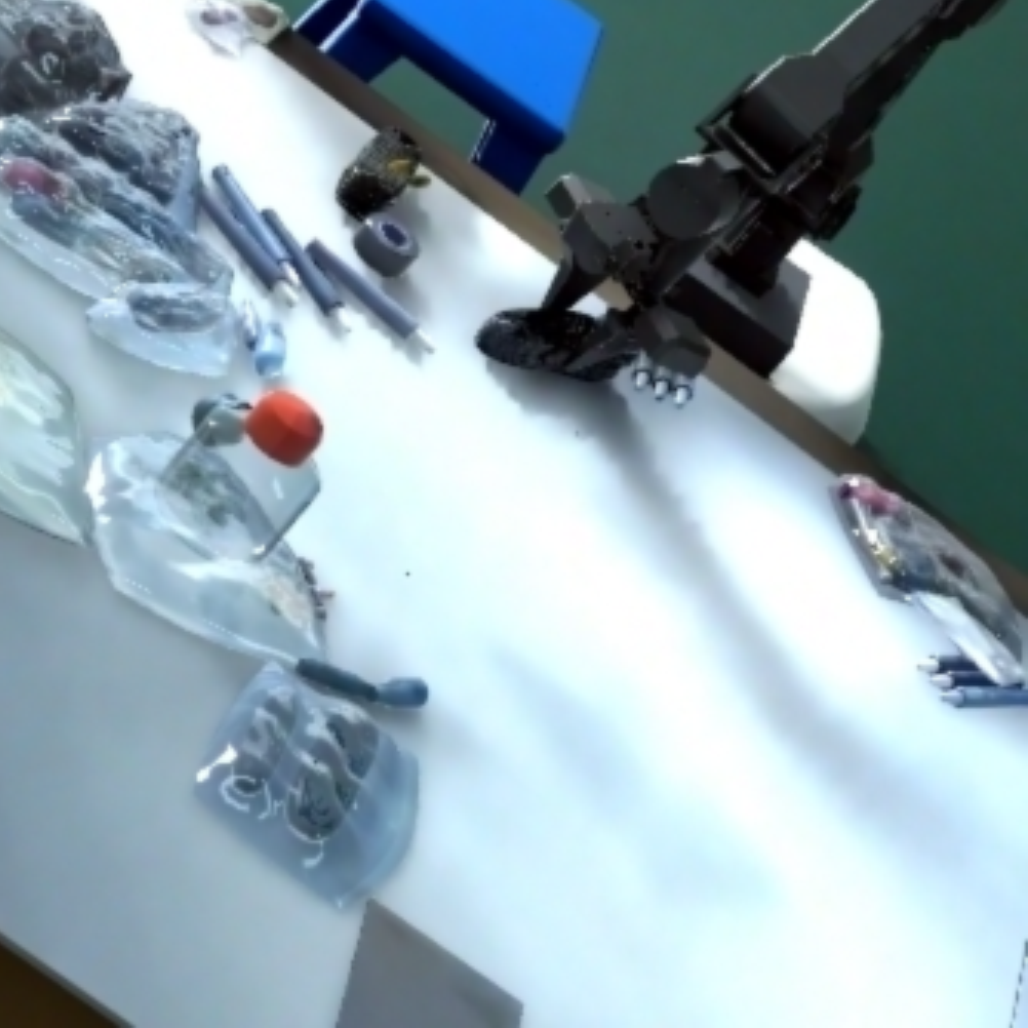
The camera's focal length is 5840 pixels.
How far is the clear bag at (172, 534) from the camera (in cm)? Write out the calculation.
Real size ≈ 20.1 cm
Edge pixels: (89, 455), (302, 658)
Size in pixels = √((302 - 89)² + (658 - 455)²) = 294 px
Depth = focal length · real size / size in pixels = 5840 · 20.1 / 294 = 399.3 cm
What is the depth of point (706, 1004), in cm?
395.5
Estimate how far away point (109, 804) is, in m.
3.70
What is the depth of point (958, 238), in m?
6.02
